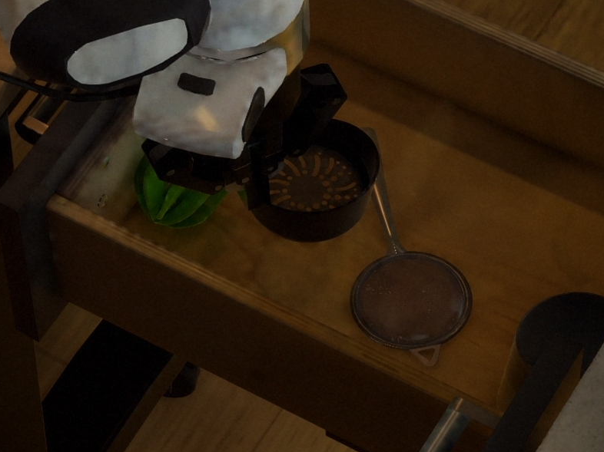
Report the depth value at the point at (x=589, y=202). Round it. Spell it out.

One hundred ninety-one centimetres

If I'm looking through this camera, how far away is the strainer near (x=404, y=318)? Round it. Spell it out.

One hundred eighty-four centimetres

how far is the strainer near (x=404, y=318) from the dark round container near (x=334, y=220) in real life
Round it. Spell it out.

Eight centimetres

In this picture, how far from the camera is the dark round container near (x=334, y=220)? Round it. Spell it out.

One hundred eighty-two centimetres

